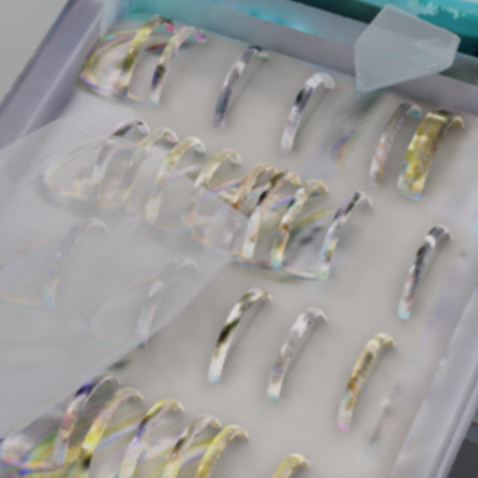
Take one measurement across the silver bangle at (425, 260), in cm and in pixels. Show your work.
Real size ≈ 5.8 cm
Opposite edges: (397, 312), (445, 225)
Size in pixels = √((445 - 397)² + (312 - 225)²) = 99 px
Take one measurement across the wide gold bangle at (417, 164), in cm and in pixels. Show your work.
Real size ≈ 5.7 cm
Opposite edges: (401, 193), (449, 111)
Size in pixels = √((449 - 401)² + (193 - 111)²) = 95 px
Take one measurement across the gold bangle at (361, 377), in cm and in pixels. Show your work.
Real size ≈ 5.7 cm
Opposite edges: (335, 426), (385, 334)
Size in pixels = √((385 - 335)² + (426 - 334)²) = 105 px
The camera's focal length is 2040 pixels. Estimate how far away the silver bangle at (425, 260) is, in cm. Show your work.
Depth = focal length · real size / size in pixels = 2040 · 5.8 / 99 = 119.5 cm
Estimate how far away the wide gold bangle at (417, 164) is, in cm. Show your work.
Depth = focal length · real size / size in pixels = 2040 · 5.7 / 95 = 122.4 cm
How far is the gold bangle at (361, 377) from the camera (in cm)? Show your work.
Depth = focal length · real size / size in pixels = 2040 · 5.7 / 105 = 110.7 cm
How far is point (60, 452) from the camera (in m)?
1.040
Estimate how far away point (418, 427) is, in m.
1.033
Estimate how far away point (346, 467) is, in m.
1.046
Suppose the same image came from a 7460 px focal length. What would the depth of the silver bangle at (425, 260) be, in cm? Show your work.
Depth = focal length · real size / size in pixels = 7460 · 5.8 / 99 = 437.1 cm
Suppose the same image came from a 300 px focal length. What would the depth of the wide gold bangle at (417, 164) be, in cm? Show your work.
Depth = focal length · real size / size in pixels = 300 · 5.7 / 95 = 18.0 cm
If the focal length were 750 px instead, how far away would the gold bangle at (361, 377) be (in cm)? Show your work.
Depth = focal length · real size / size in pixels = 750 · 5.7 / 105 = 40.7 cm
